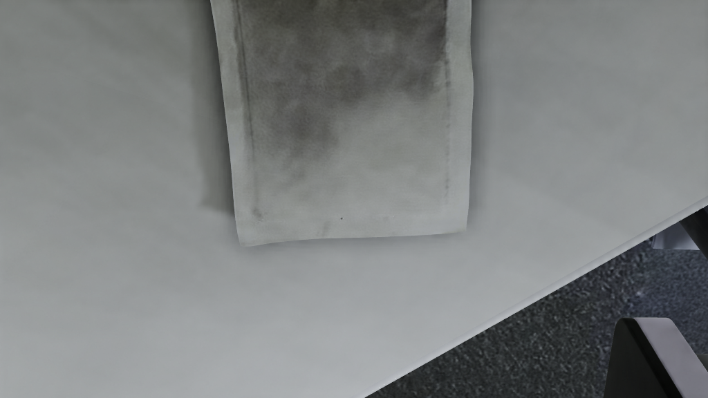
| left or right from the jaws to the spot at pixel (x=488, y=54) | Right. |
| left or right from the jaws to the spot at pixel (x=441, y=36) | Right. |
| left or right from the jaws to the spot at pixel (x=590, y=96) | Right. |
| end effector approach offset of the spot at pixel (x=441, y=36) | 8.9 cm. |
| the spot at pixel (x=488, y=54) approach depth from the gripper tips | 9.5 cm. |
| the spot at pixel (x=488, y=54) up/down from approach axis (gripper frame) | 1.7 cm up. |
| camera-to-spot at pixel (x=590, y=96) distance | 20.2 cm. |
